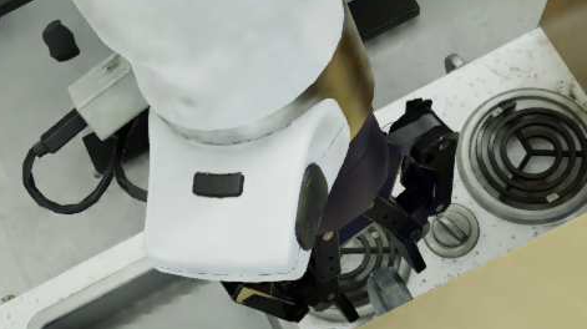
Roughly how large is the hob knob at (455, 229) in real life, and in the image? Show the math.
True size ≈ 3.6 cm
Edge pixels: (432, 229), (471, 229)
Size in pixels = 471 - 432 = 39 px
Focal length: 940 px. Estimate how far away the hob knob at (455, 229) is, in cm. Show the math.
Distance = focal length × true size / size in pixels = 940 × 3.6 / 39 = 86.8 cm
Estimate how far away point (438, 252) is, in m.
0.899
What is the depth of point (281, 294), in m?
0.487
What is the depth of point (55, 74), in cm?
167.1
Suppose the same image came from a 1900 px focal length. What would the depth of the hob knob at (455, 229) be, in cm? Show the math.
Distance = focal length × true size / size in pixels = 1900 × 3.6 / 39 = 175.4 cm
